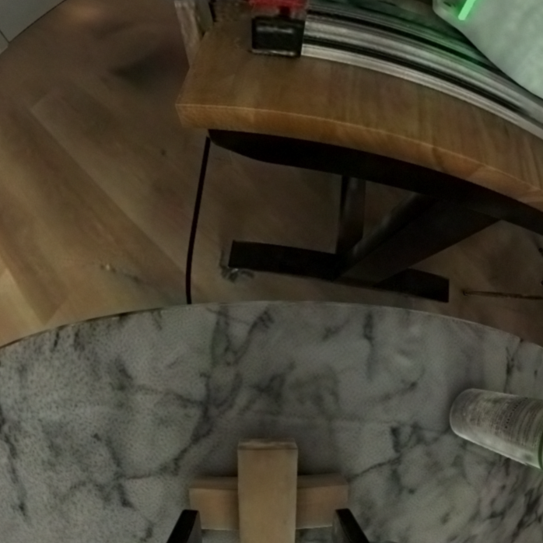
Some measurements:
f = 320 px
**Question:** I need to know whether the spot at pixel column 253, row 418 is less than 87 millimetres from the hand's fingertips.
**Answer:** Yes.

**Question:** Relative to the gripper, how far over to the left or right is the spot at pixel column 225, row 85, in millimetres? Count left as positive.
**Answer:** 28

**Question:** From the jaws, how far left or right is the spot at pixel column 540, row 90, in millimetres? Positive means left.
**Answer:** -248

